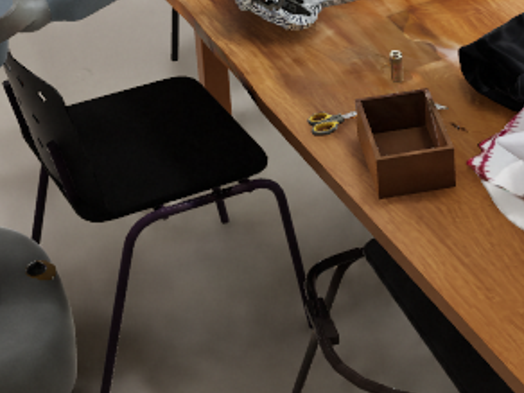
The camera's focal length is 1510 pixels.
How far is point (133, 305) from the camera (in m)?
3.488
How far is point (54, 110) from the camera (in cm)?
288.1
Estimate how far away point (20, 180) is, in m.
3.929
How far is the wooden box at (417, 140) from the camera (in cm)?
272.5
